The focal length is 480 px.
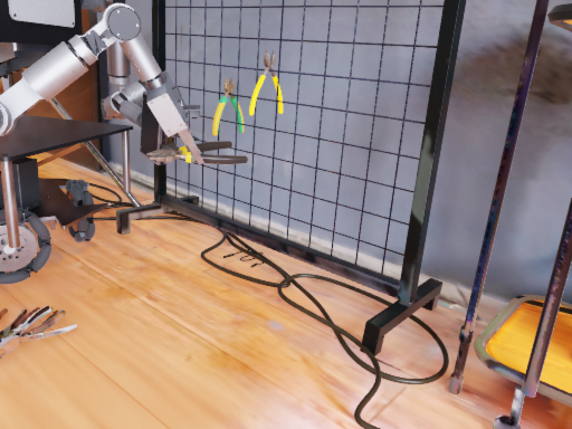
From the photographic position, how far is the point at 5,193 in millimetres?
920

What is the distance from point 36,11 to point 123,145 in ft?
1.346

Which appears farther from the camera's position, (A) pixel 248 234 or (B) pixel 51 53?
(A) pixel 248 234

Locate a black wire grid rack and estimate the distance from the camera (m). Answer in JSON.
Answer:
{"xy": [450, 39], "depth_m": 0.859}

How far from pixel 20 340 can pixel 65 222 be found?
1.036 ft

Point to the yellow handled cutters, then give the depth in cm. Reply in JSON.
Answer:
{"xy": [270, 62], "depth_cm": 116.8}

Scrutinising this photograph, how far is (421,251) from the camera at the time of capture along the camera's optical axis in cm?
99.5

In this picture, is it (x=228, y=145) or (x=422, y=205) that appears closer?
(x=422, y=205)

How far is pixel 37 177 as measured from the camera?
120.5 cm

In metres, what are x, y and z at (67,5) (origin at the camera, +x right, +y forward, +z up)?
(-0.505, 1.121, 0.485)

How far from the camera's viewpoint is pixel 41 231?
3.571 feet

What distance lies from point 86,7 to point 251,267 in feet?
2.747

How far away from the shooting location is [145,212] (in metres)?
1.504

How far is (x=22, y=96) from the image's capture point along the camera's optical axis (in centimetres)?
83.5

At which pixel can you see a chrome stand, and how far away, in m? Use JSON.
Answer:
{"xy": [106, 165], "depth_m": 1.583}

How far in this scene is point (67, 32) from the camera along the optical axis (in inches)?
44.86

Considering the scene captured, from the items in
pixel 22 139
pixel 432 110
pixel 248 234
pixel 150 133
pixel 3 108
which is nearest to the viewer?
pixel 3 108

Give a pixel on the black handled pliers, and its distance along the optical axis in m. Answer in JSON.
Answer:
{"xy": [182, 154], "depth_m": 1.045}

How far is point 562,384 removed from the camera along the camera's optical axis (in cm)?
70.4

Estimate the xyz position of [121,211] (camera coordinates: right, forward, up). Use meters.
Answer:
(-0.493, 1.450, 0.008)

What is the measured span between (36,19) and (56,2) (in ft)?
0.276
